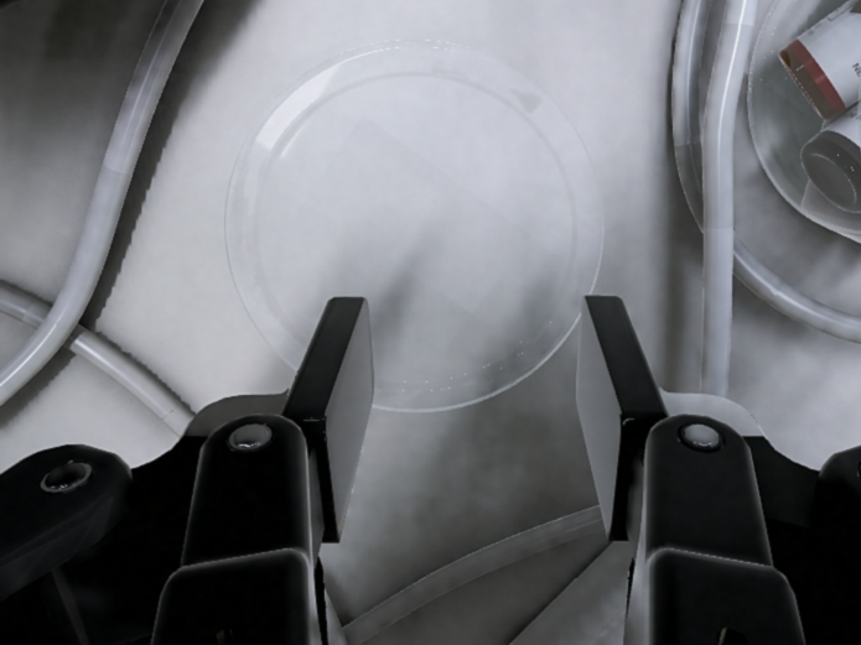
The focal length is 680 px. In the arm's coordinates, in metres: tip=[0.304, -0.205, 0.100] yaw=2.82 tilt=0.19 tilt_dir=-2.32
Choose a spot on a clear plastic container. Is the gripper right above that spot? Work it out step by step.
Clear plastic container: at (813, 22)
Going straight down, the gripper lands at: (451, 240)
Gap right in the image ≈ 0.092 m
Gap up in the image ≈ 0.062 m
Image right, in the arm's axes = (cos(yaw), sin(yaw)) = (cos(2.82), sin(2.82)) = (-0.949, 0.316)
Image up, in the arm's axes = (-sin(yaw), cos(yaw)) = (-0.316, -0.949)
Move = gap right × image right + gap up × image up = 0.092 × (-0.949, 0.316) + 0.062 × (-0.316, -0.949) = (-0.107, -0.030) m
New position = tip + move = (0.304, -0.205) + (-0.107, -0.030) = (0.197, -0.235) m
Length of the move = √((-0.107)² + (-0.030)²) = 0.111 m
Lined up (within 0.02 m)? 0.111 ≥ 0.02, so no
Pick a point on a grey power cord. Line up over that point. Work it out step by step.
Grey power cord: at (712, 218)
Going straight down, the gripper lands at: (451, 240)
Gap right in the image ≈ 0.070 m
Gap up in the image ≈ 0.013 m
Image right, in the arm's axes = (cos(yaw), sin(yaw)) = (cos(2.82), sin(2.82)) = (-0.949, 0.316)
Image up, in the arm's axes = (-sin(yaw), cos(yaw)) = (-0.316, -0.949)
Move = gap right × image right + gap up × image up = 0.070 × (-0.949, 0.316) + 0.013 × (-0.316, -0.949) = (-0.071, 0.010) m
New position = tip + move = (0.304, -0.205) + (-0.071, 0.010) = (0.233, -0.195) m
Length of the move = √((-0.071)² + 0.010²) = 0.072 m
Lined up already (within 0.02 m)? 0.072 ≥ 0.02, so no
